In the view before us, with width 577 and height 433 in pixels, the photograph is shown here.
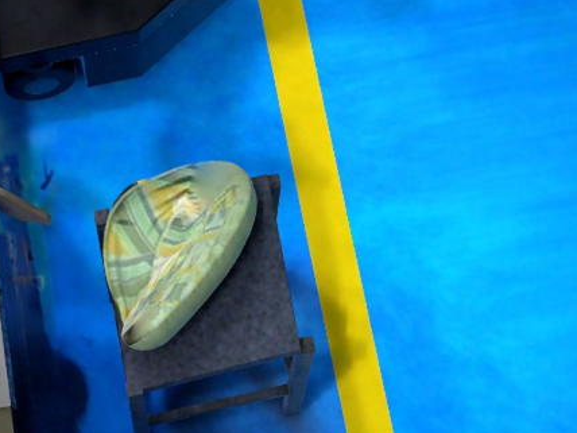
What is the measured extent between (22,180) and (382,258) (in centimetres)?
85.9

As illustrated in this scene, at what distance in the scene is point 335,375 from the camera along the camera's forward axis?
477.0 cm

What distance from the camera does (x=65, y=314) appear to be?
4801 millimetres

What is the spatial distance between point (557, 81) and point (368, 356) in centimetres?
83.8

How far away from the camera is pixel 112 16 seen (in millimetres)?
4753

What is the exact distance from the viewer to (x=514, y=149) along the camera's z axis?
4.987 meters

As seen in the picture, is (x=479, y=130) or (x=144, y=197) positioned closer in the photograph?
(x=144, y=197)

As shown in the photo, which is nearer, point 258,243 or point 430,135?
point 258,243

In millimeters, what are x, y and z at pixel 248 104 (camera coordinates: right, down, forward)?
(-95, -266, 5005)

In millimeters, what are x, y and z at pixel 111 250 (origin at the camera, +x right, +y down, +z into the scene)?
(-364, 69, 4324)

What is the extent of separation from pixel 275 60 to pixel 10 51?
2.231 feet

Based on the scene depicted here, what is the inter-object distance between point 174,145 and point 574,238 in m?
0.966

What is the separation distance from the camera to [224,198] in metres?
4.316

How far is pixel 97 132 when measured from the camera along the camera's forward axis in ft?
16.292

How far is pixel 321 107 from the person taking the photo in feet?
16.432

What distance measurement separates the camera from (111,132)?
4967mm
